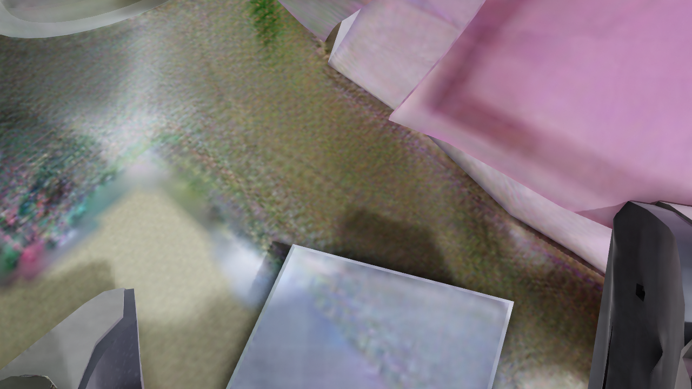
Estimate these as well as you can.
I want to know how far the spot at pixel (669, 178) is from the camera. Use cm. -> 7.7 cm
Distance of the spot at pixel (408, 353) relative to the spot at pixel (467, 335)? Use cm. -> 1.3 cm
The spot at pixel (626, 258) is how far from the camera? Use cm. -> 8.3 cm
How much further away from here is the spot at pixel (467, 335) than the spot at pixel (608, 119)? Use cm. -> 5.4 cm
Give me the depth of the spot at pixel (490, 58). Use cm. -> 7.7 cm
In terms of depth, which comes first from the camera: the spot at pixel (31, 363) or the spot at pixel (408, 353)? -> the spot at pixel (31, 363)
In three-dimensional space, how far apart are the spot at pixel (669, 178) and the spot at pixel (608, 119)? Use cm. -> 1.1 cm
